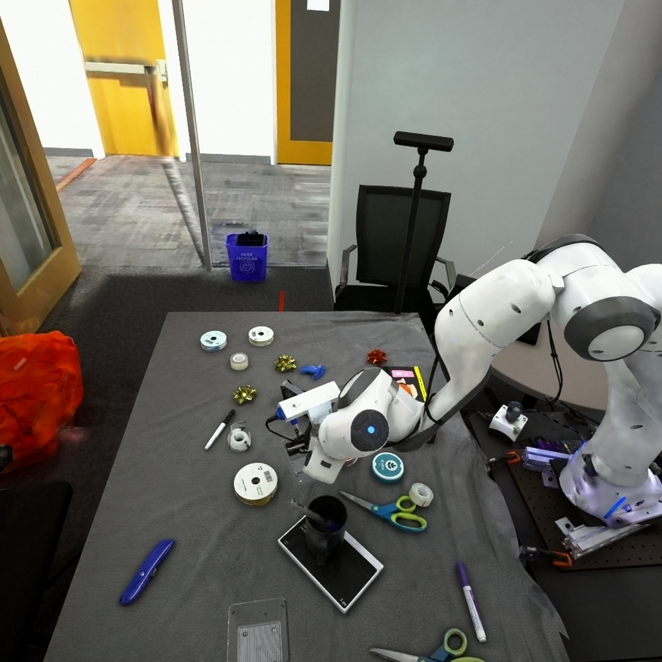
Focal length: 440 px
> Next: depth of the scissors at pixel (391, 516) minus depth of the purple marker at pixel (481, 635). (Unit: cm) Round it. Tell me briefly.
18cm farther.
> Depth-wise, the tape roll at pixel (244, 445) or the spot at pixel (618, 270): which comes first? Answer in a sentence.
The spot at pixel (618, 270) is in front.
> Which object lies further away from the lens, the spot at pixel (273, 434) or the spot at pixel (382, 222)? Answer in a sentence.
The farther one is the spot at pixel (382, 222).
